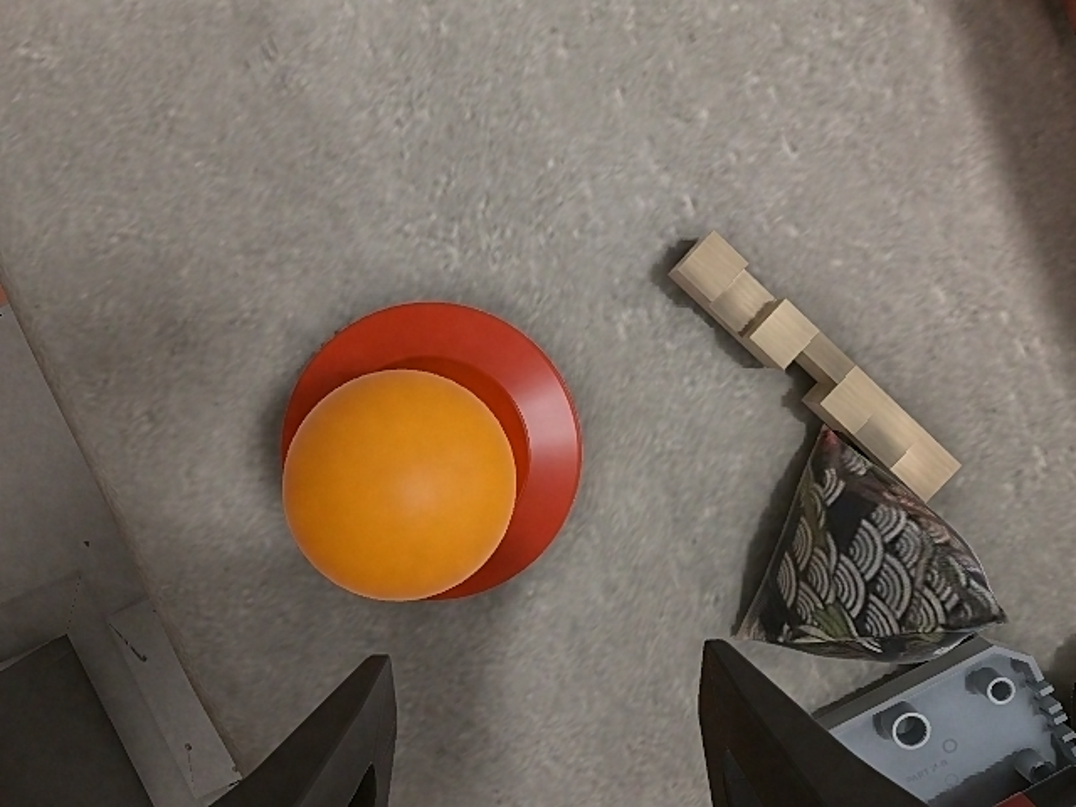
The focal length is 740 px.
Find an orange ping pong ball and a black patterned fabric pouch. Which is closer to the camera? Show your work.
Orange ping pong ball: pixel (402, 453), depth ≈ 11.5 cm
Black patterned fabric pouch: pixel (844, 533), depth ≈ 15.8 cm
Compare the depths: 11.5 < 15.8
Closer to the camera: orange ping pong ball
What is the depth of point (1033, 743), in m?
0.183
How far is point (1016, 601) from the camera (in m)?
0.183
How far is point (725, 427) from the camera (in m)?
0.179
